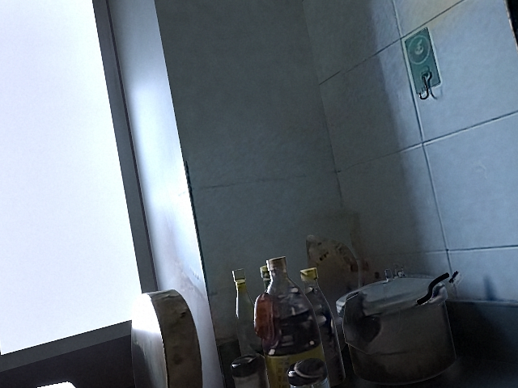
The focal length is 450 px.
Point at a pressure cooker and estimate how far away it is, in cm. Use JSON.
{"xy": [397, 339], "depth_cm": 88.4}
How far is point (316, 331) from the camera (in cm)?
85.9
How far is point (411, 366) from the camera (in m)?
0.879
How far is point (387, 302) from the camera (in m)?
0.886
